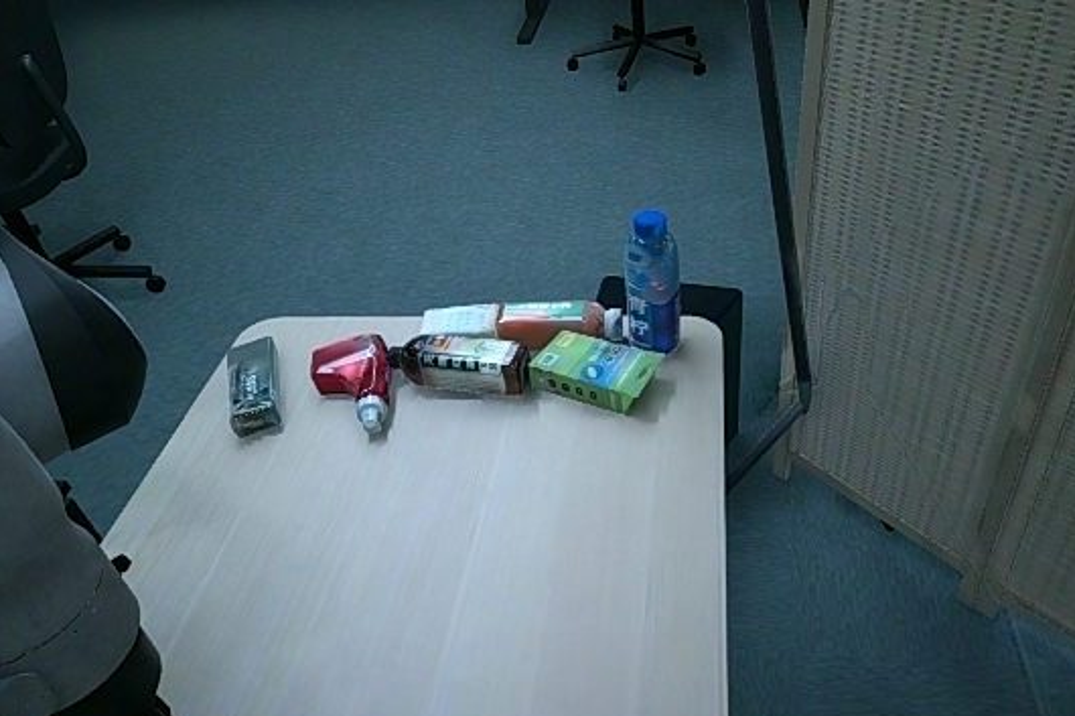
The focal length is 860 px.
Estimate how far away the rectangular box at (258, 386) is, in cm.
110.8
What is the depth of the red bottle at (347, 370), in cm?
110.4
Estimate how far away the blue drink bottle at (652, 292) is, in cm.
109.2
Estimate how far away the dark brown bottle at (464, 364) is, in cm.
110.3
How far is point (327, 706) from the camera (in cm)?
80.3
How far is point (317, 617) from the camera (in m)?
0.88
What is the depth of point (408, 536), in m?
0.95
